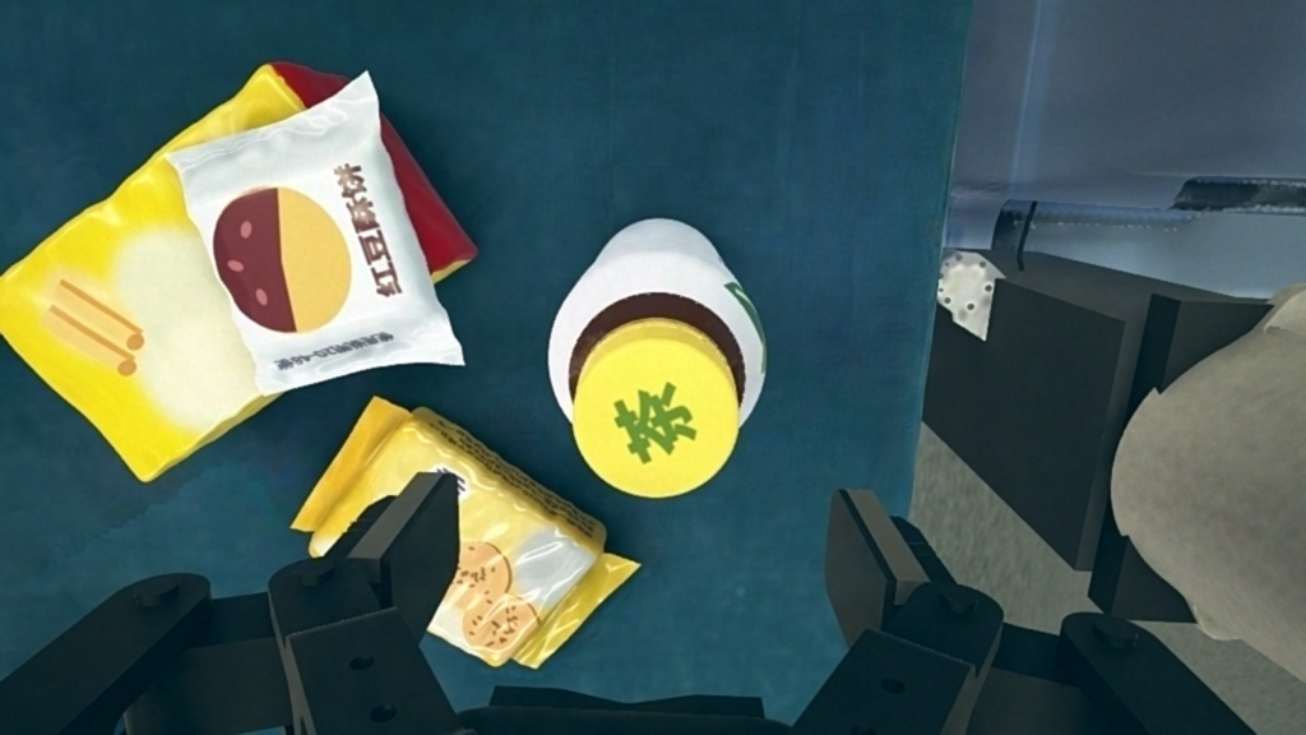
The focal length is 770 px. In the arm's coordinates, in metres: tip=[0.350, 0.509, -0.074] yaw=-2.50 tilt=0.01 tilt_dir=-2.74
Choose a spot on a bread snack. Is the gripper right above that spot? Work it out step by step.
Bread snack: at (333, 310)
Where the gripper would land: (645, 471)
Offset right in the picture: about -0.116 m
Offset up in the picture: about 0.015 m
Picture right, in the arm's axes = (cos(yaw), sin(yaw)) = (cos(-2.50), sin(-2.50)) = (-0.801, -0.598)
Picture up, in the arm's axes = (-sin(yaw), cos(yaw)) = (0.598, -0.801)
Move = offset right * picture right + offset up * picture up = -0.116 * (-0.801, -0.598) + 0.015 * (0.598, -0.801) = (0.102, 0.057) m
New position = tip + move = (0.350, 0.509) + (0.102, 0.057) = (0.452, 0.566) m
Distance to move = sqrt(0.102^2 + 0.057^2) = 0.117 m
Lined up (within 0.02 m)? 0.117 >= 0.02, so no
